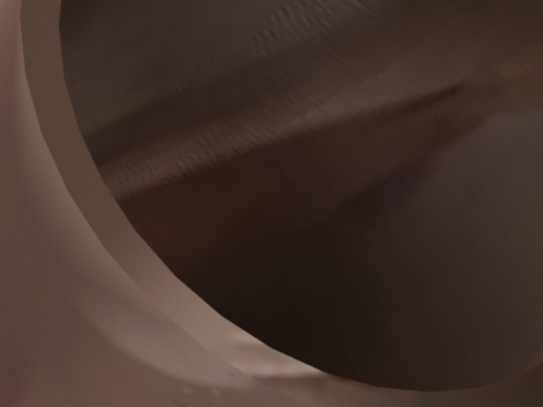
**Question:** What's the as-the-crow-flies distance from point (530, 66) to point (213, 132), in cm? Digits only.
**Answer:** 8.1

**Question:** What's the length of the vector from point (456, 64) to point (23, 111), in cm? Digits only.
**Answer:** 10.2

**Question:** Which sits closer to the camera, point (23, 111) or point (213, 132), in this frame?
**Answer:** point (23, 111)

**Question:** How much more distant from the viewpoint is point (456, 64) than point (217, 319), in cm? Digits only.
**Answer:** 8.9

